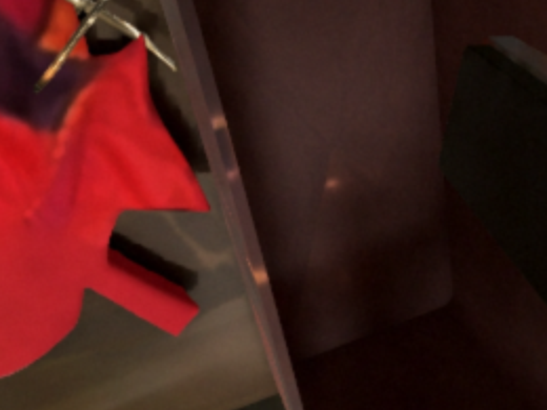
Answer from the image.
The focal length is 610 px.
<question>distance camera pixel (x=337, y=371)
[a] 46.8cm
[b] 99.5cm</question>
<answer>[a] 46.8cm</answer>
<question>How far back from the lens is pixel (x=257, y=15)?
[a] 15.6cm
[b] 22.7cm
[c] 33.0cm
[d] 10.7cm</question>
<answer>[c] 33.0cm</answer>
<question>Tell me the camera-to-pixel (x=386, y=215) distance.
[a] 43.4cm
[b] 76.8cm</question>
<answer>[a] 43.4cm</answer>
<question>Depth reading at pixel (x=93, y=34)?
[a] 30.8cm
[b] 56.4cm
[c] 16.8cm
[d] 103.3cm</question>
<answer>[a] 30.8cm</answer>
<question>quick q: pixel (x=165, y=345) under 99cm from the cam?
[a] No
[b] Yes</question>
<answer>[b] Yes</answer>
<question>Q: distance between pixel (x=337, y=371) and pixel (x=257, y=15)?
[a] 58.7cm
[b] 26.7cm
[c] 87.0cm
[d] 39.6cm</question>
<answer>[b] 26.7cm</answer>
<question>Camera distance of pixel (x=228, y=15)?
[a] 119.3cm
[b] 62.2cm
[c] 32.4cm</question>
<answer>[c] 32.4cm</answer>
